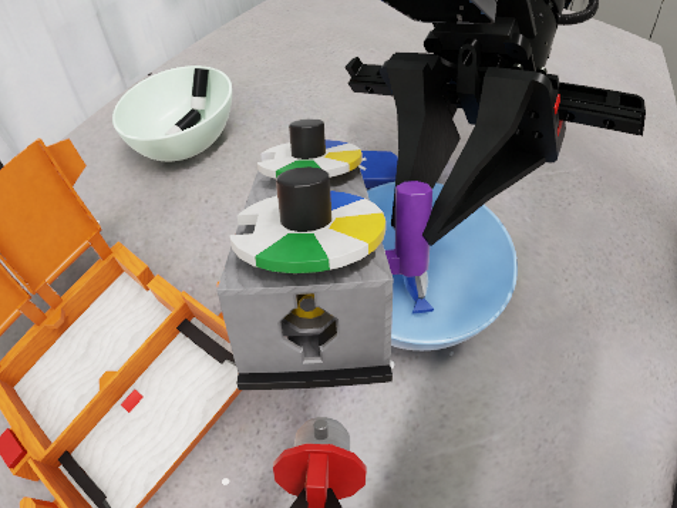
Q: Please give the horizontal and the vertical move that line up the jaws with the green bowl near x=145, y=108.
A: Shift 8.1 inches left and 3.1 inches up.
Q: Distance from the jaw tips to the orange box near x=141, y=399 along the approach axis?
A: 4.9 inches forward.
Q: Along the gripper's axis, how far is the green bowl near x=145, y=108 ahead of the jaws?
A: 14.8 inches or so.
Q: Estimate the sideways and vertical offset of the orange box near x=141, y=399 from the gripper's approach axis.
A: It's 4.9 inches left and 3.6 inches down.
